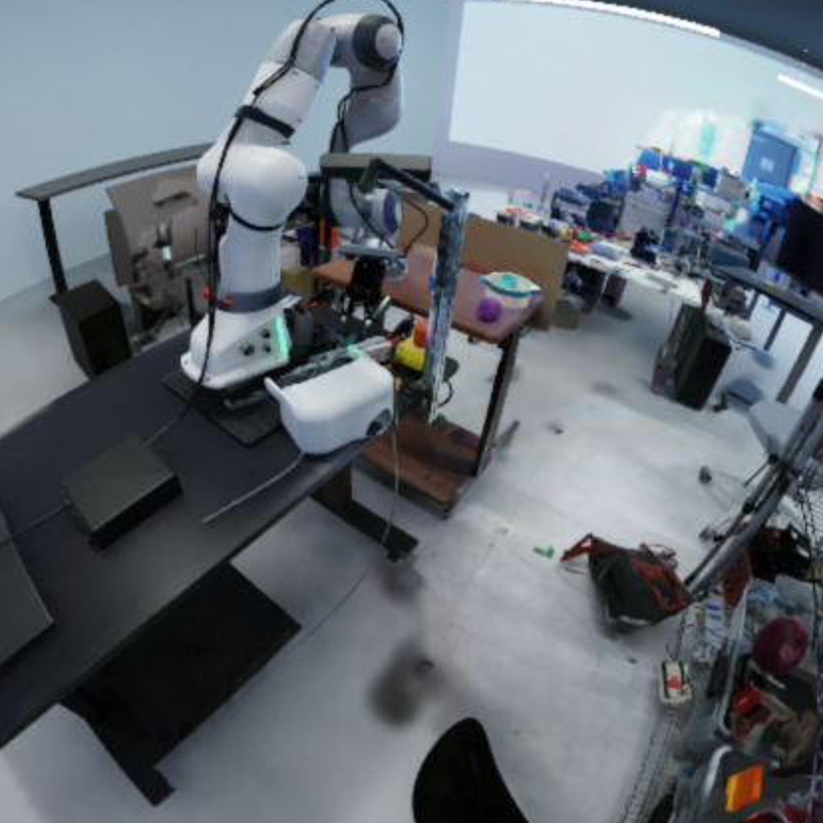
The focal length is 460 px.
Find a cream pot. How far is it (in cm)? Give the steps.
Location: (507, 297)
Edges: (481, 276), (528, 300)
Span in pixels = √((528 - 481)² + (300 - 276)²) = 53 px
Actual span ≈ 14.0 cm
Depth = focal length × actual span / span in pixels = 460 × 14.0 / 53 = 121.5 cm
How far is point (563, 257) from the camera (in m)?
1.235
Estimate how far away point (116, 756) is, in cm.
72.8
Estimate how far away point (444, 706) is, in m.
1.039
